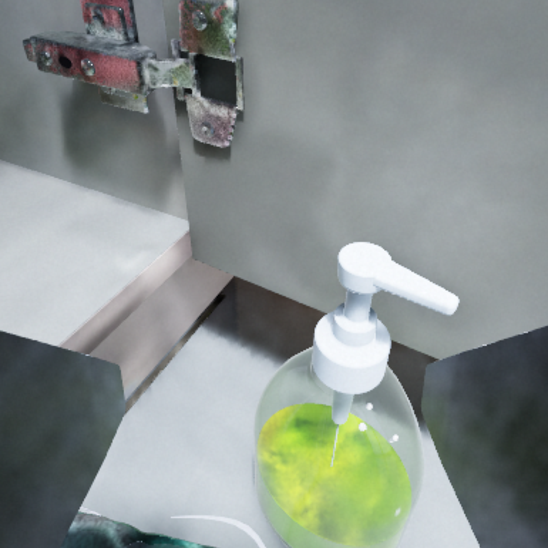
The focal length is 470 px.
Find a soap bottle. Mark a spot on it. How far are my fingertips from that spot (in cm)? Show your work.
Where the fingertips would meet: at (273, 385), depth ≈ 9.8 cm
Soap bottle: at (359, 416), depth ≈ 17.9 cm
Ahead = object depth − fingertip depth = 17.9 − 9.8 = 8.1 cm
Right of the fingertips ≈ 3.1 cm
Down from the fingertips ≈ 3.9 cm
Straight-line distance = √(ahead² + right² + down²) = √(8.1² + 3.1² + 3.9²) = 9.5 cm
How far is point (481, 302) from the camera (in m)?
0.190
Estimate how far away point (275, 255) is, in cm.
23.6
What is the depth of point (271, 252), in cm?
23.6
